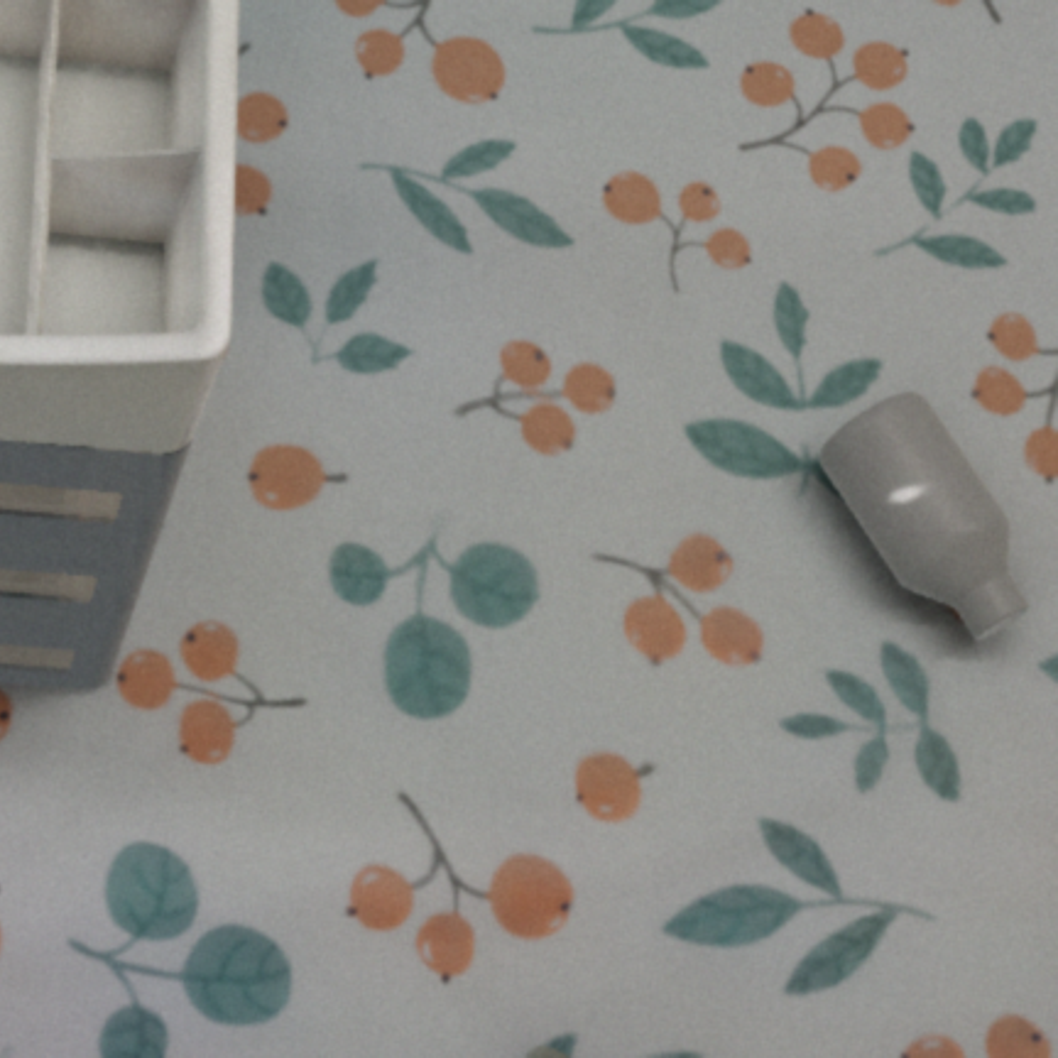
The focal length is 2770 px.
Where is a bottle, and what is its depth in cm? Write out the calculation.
Location: (944, 495)
Edges: (862, 413), (1004, 626)
Size in the image = √((1004 - 862)² + (626 - 413)²) = 256 px
Physical size ≈ 9.0 cm
Distance = focal length × physical size / size in the image = 2770 × 9.0 / 256 = 97.4 cm
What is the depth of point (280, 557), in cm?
99.0
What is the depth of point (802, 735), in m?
0.98
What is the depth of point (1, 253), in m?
0.80
